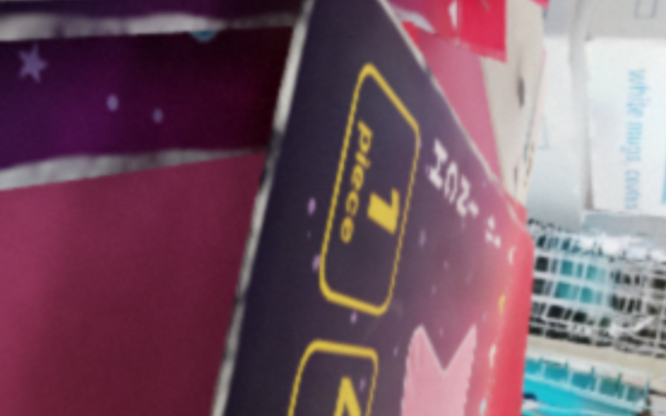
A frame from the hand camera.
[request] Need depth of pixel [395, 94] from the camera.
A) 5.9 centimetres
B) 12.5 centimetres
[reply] B) 12.5 centimetres
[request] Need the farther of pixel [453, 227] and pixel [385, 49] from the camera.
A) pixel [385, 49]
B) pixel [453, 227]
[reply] B) pixel [453, 227]
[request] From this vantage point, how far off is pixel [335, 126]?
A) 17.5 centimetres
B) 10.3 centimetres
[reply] B) 10.3 centimetres
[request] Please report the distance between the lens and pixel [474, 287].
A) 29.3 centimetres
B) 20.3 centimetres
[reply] B) 20.3 centimetres
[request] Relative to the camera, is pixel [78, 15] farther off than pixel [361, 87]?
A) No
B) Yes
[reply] A) No
